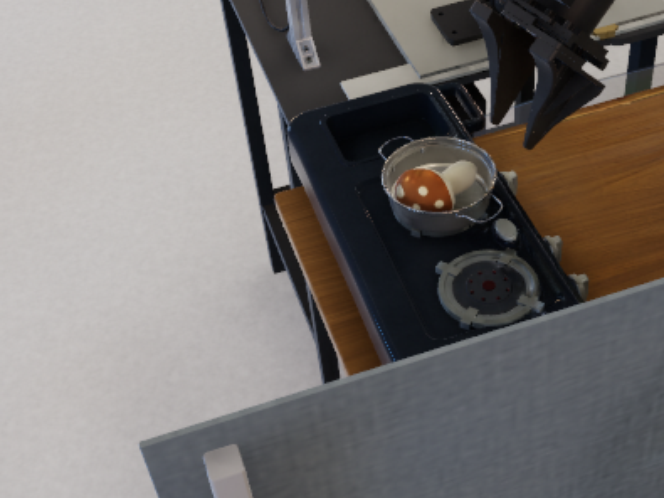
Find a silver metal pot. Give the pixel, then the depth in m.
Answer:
[474,202], 0.895 m

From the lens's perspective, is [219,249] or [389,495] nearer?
[389,495]

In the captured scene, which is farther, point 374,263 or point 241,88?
point 241,88

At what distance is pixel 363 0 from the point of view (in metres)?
1.279

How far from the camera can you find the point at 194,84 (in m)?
2.328

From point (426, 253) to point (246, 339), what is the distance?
938 mm

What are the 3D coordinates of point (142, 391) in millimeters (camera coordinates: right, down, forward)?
(-306, 229, 1759)

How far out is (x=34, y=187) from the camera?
213.8 cm

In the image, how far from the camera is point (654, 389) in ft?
2.276

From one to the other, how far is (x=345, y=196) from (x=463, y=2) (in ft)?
1.230

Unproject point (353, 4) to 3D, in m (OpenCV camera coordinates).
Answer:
(0.026, -0.290, 1.276)

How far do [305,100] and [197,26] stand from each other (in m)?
1.407

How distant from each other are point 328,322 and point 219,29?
1.663m

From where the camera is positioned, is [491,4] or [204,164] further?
[204,164]

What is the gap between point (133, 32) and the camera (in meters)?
2.491

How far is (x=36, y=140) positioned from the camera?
2243mm

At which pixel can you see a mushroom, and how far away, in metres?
(439, 185), 0.897 metres

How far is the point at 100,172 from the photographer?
7.059 feet

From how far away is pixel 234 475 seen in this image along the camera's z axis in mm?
582
